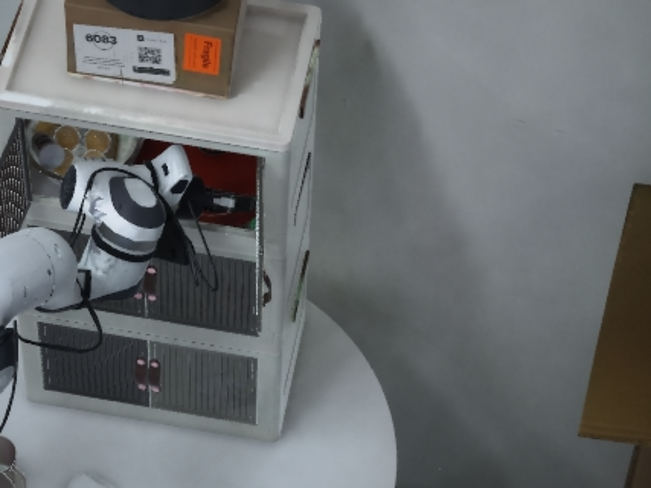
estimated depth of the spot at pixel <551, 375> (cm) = 411
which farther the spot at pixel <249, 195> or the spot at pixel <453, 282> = spot at pixel <453, 282>
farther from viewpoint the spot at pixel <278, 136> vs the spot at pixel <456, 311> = spot at pixel <456, 311>
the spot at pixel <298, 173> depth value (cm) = 347
